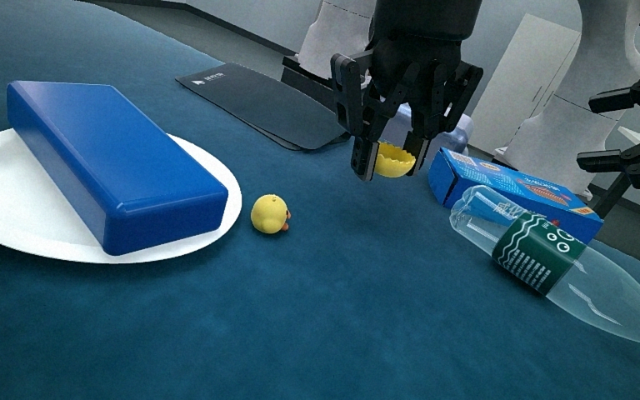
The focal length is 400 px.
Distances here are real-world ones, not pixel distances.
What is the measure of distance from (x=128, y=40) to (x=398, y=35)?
0.575 metres

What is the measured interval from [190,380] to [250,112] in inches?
16.12

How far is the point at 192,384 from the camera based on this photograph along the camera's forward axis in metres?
0.213

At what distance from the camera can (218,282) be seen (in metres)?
0.281

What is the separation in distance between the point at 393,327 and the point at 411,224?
171 mm

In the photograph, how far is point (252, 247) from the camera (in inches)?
12.82

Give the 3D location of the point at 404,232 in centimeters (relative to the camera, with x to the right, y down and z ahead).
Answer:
(9.0, 3.4, 42.9)

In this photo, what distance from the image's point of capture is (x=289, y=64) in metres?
0.909

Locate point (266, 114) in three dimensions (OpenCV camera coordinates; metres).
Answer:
(-0.075, -0.119, 0.561)

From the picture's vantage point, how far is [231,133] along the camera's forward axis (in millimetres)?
500

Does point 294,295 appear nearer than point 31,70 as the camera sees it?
Yes

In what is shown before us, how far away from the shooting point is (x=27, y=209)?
276 mm

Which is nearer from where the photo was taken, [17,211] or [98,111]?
[17,211]

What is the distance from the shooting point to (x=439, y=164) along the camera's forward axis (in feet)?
1.848

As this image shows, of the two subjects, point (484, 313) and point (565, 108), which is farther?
point (565, 108)

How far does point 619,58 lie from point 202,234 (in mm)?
677

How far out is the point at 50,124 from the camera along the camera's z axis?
27.6cm

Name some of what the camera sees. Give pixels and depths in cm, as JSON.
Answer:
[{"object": "yellow rubber duck", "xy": [275, 212], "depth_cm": 33.5}, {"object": "small yellow cup", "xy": [389, 167], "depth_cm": 34.3}, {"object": "clear water bottle", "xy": [600, 280], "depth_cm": 35.9}]
